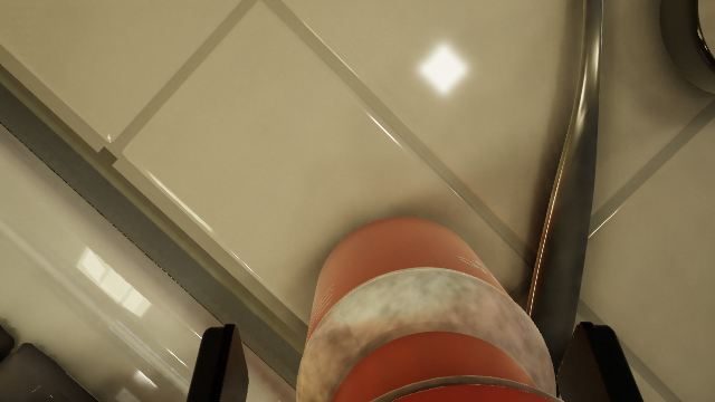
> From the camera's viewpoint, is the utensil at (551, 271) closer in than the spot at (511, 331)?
nope
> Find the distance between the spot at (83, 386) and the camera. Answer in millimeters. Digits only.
165
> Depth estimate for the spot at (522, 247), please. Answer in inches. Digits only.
6.1
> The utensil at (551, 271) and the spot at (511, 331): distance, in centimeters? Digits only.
6.0
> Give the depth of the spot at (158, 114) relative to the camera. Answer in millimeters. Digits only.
149
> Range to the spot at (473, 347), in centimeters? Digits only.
8.2
